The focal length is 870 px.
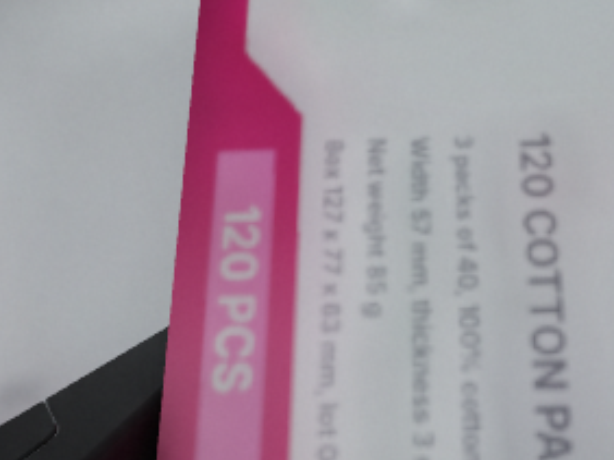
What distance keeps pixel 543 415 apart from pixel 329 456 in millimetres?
19

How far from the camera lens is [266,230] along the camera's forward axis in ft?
0.28

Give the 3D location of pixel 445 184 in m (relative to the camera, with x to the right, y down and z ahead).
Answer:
(0.014, -0.004, 0.085)

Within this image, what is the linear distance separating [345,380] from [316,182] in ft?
0.07

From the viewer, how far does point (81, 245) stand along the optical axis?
16.4 centimetres

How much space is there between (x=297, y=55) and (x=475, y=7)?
20mm

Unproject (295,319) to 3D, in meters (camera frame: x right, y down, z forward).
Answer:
(-0.001, 0.008, 0.082)

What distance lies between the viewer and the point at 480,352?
77mm

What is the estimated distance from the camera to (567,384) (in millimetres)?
74

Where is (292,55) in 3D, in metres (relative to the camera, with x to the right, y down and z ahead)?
(-0.001, -0.018, 0.095)

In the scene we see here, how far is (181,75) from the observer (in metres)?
0.18

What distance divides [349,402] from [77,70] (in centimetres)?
12.3

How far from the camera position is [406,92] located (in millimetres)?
90

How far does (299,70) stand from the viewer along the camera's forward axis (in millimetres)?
94

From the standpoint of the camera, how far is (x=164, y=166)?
16.8 cm

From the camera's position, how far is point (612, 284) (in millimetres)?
78

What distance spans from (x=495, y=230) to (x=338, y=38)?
0.091ft
